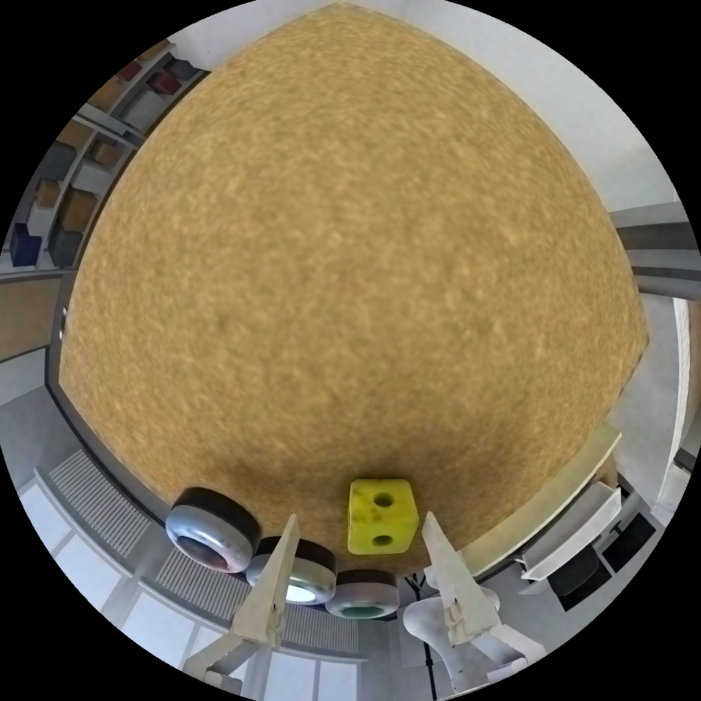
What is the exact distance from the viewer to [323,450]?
0.423 ft

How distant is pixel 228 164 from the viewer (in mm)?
90

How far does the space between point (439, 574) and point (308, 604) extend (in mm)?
146

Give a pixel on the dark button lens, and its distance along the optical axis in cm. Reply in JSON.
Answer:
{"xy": [208, 556], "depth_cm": 10.9}

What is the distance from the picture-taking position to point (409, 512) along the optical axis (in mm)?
107

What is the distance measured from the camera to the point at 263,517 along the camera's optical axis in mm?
146

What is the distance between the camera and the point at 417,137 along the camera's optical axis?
88 millimetres

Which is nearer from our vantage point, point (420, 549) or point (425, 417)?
point (425, 417)

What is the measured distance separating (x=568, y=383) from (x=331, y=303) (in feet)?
0.523

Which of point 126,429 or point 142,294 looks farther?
point 126,429

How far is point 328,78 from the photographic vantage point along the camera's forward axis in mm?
76

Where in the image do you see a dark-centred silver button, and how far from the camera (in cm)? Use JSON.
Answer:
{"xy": [240, 528], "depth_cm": 12.7}

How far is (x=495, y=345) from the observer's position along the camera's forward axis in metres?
0.114

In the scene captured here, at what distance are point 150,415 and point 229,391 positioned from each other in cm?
7.4

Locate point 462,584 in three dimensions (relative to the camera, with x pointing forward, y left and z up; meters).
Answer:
(0.058, -0.043, -0.089)

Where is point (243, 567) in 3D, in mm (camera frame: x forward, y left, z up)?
(117, 75, -152)

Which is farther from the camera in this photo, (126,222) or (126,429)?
(126,429)

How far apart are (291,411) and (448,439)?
3.44 inches

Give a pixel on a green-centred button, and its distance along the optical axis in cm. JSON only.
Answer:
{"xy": [385, 584], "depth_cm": 15.2}

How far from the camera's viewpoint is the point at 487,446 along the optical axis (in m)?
0.130
